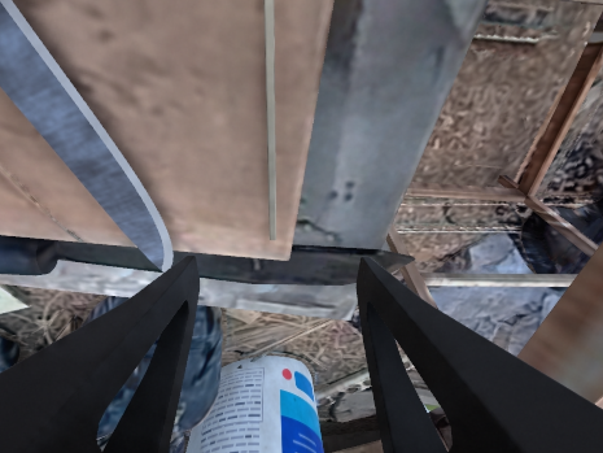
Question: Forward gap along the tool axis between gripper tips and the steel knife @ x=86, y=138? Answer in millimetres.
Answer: Roughly 50 mm ahead of the tips.

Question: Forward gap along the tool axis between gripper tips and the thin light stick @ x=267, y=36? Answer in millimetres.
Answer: Roughly 54 mm ahead of the tips.

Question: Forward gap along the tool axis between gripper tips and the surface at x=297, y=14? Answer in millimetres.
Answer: Roughly 57 mm ahead of the tips.

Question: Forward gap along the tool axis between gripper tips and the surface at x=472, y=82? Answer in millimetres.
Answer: Roughly 331 mm ahead of the tips.

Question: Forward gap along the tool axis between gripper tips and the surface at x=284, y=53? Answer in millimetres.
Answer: Roughly 57 mm ahead of the tips.

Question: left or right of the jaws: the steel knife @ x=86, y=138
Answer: My answer: left.

